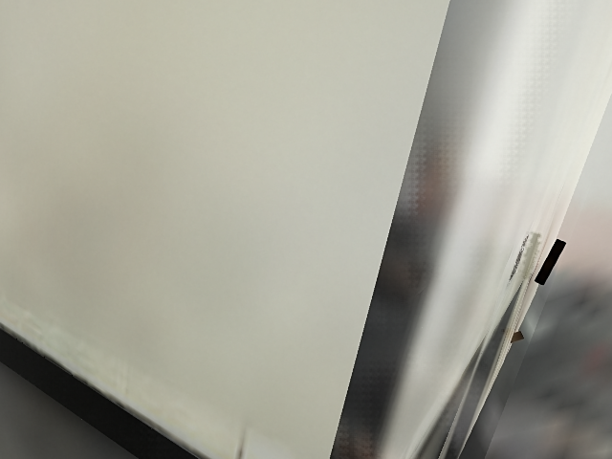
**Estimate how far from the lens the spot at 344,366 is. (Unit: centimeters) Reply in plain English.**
About 56.6cm.

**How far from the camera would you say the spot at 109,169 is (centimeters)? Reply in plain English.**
Looks like 68.0cm.

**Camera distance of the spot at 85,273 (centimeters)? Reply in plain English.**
74.9cm, roughly.

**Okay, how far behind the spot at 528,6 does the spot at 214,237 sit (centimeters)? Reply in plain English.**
About 17.5cm.

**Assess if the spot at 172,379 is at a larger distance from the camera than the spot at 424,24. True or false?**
true

